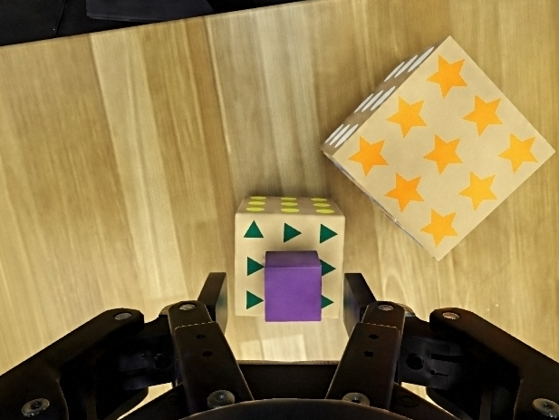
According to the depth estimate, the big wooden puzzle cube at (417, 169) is 194 millimetres from the camera.
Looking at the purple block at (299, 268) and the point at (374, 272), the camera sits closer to the purple block at (299, 268).
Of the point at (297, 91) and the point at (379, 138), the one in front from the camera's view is the point at (379, 138).
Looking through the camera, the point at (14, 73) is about 254 millimetres away.
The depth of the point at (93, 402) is 115 millimetres.
